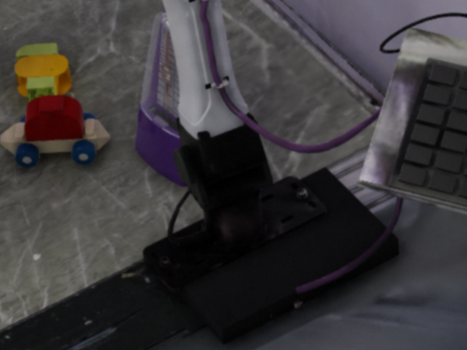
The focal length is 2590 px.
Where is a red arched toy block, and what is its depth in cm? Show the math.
Pixel: (62, 111)
Edges: (25, 119), (82, 116)
Size in pixels = √((82 − 25)² + (119 − 116)²) = 57 px
True size ≈ 6.5 cm
Depth = focal length × true size ÷ size in pixels = 2590 × 6.5 ÷ 57 = 295.4 cm
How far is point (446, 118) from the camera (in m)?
2.411
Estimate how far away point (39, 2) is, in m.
3.159
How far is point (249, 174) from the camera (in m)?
2.752
